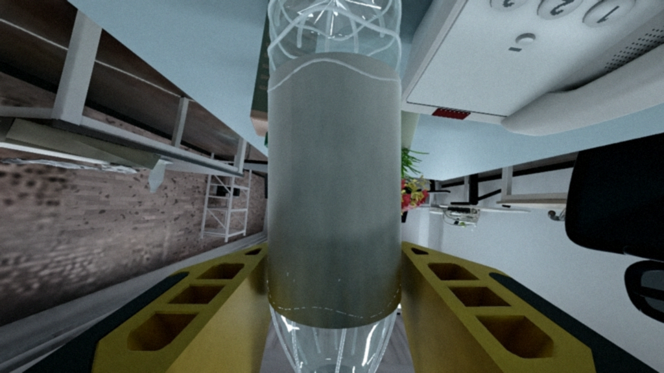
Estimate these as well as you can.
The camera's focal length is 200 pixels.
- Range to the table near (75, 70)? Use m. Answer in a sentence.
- The depth is 0.781 metres.
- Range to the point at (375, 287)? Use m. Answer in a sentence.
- The depth is 0.063 metres.
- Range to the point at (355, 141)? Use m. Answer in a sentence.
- The depth is 0.061 metres.
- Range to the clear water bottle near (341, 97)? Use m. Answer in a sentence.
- The depth is 0.060 metres.
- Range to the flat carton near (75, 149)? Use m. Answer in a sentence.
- The depth is 0.820 metres.
